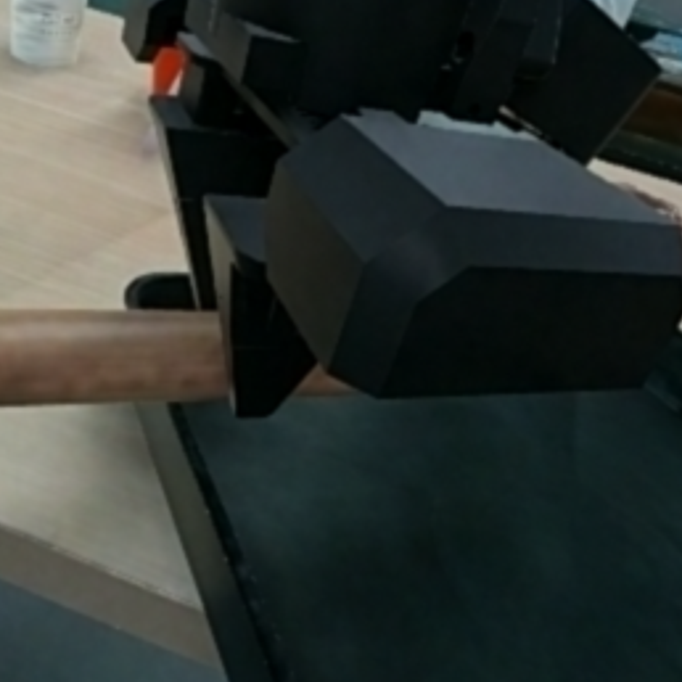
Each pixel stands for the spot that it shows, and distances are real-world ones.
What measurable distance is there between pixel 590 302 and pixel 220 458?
0.18m

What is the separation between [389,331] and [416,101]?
7.7cm

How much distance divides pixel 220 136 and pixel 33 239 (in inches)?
8.13

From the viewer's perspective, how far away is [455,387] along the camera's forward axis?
0.11 m

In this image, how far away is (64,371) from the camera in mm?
174

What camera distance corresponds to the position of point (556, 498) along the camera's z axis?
0.31 meters

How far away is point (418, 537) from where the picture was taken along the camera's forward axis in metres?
0.27

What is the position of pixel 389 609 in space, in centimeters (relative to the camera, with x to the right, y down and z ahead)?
(1.2, 8.0, 23.6)

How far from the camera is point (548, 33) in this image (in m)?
0.16

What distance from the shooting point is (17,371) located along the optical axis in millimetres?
168

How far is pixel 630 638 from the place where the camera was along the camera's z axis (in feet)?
0.85

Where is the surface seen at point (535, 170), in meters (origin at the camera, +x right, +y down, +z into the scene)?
(0.030, -0.028, 0.119)

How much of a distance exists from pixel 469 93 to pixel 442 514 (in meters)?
0.17

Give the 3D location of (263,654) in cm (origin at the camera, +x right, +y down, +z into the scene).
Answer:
(-2.0, 7.0, 17.3)

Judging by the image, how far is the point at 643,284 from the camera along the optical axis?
0.362ft

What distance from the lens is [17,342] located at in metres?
0.17
